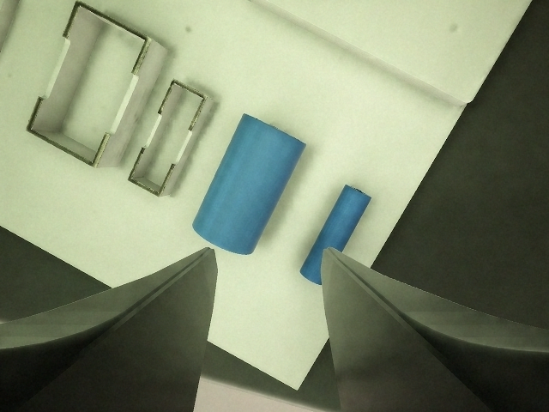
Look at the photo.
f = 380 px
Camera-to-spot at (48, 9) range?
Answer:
Roughly 20 centimeters
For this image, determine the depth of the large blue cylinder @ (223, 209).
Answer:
Roughly 17 centimeters
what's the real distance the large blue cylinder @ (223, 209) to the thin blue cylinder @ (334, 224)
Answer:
Roughly 5 centimeters
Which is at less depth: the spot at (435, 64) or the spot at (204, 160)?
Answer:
The spot at (435, 64)
